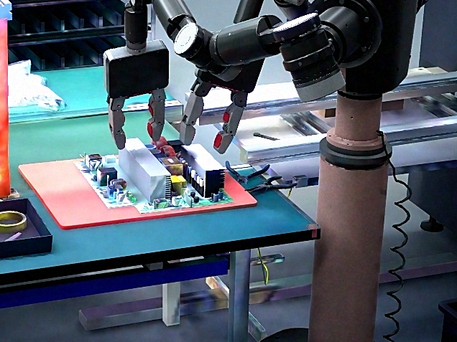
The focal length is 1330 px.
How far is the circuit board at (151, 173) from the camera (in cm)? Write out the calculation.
Physical size ≈ 32.6 cm
Edge pixels: (88, 181), (221, 166)
Size in pixels = √((221 - 88)² + (181 - 166)²) = 134 px
Distance = focal length · physical size / size in pixels = 1330 · 32.6 / 134 = 323.6 cm
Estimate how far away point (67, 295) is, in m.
3.239
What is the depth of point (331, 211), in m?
2.999
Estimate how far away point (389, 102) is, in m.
3.964
